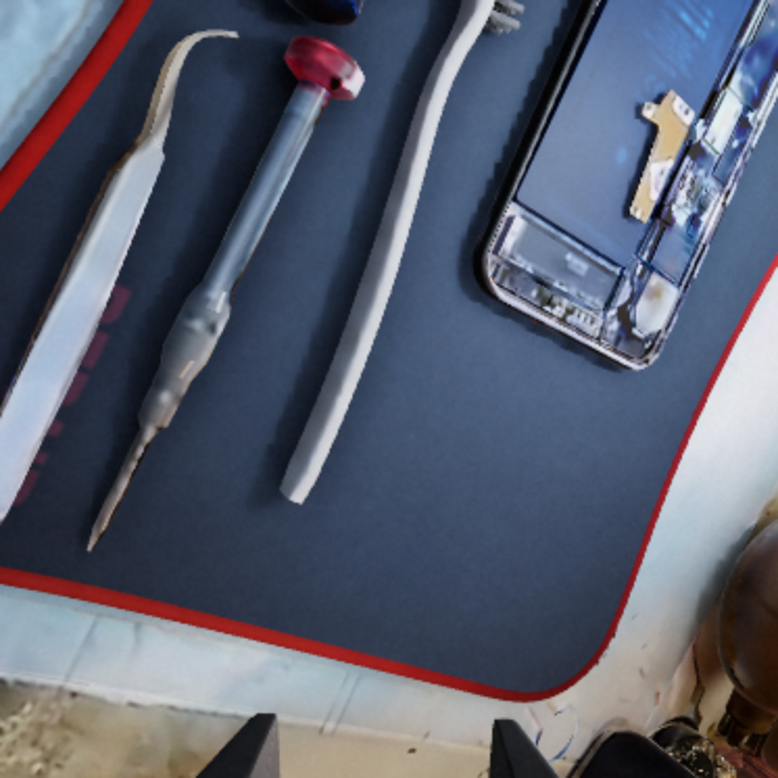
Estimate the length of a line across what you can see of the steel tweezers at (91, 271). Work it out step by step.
Actual size ≈ 1.0 cm
Endpoints: (67, 260), (114, 282)
Apparent size = √((114 - 67)² + (282 - 260)²) = 52 px
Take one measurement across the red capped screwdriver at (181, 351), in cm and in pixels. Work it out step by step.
Actual size ≈ 11.8 cm
Endpoints: (89, 536), (335, 45)
Apparent size = √((335 - 89)² + (536 - 45)²) = 549 px
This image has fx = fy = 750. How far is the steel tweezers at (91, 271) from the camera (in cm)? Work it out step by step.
Depth = focal length · actual size / apparent size = 750 · 1.0 / 52 = 14.4 cm
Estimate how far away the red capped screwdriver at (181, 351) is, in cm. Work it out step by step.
Depth = focal length · actual size / apparent size = 750 · 11.8 / 549 = 16.1 cm
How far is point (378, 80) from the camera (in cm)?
17.6
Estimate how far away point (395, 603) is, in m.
0.218
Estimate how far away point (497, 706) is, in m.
0.256
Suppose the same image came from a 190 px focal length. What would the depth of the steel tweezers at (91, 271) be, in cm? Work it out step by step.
Depth = focal length · actual size / apparent size = 190 · 1.0 / 52 = 3.7 cm
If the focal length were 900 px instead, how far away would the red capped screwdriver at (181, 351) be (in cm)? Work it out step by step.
Depth = focal length · actual size / apparent size = 900 · 11.8 / 549 = 19.3 cm
